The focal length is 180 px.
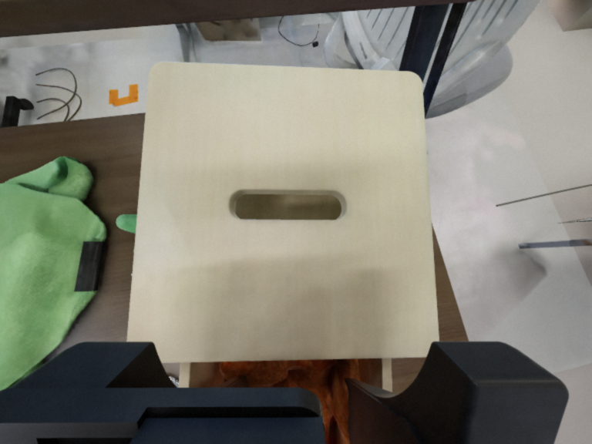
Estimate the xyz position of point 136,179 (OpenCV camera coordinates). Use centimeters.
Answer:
(-18.5, -4.9, 21.2)

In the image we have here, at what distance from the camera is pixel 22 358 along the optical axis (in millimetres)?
159

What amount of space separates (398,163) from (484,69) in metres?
0.85

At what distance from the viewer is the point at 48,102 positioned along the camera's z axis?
99.4 cm

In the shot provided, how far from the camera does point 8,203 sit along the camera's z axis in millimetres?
180

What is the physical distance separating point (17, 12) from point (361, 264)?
23.3 centimetres

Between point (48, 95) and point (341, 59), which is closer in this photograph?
point (341, 59)

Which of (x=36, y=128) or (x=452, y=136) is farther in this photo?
(x=452, y=136)

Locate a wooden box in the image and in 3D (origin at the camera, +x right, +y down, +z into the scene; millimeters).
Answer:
(233, 262), at (-30, 20, 88)

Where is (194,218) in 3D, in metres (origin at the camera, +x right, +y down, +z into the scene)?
(-0.050, -0.002, 0.089)

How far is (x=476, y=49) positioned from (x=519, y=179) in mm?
1124

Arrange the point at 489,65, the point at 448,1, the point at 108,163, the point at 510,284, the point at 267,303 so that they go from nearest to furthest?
the point at 267,303, the point at 448,1, the point at 108,163, the point at 489,65, the point at 510,284

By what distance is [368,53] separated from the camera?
1.680 feet

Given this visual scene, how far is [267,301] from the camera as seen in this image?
8.7 centimetres

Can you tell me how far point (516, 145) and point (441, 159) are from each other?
495 mm

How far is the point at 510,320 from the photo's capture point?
2.928 ft

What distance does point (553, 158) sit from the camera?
108.5 cm

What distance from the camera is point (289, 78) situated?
3.84 inches
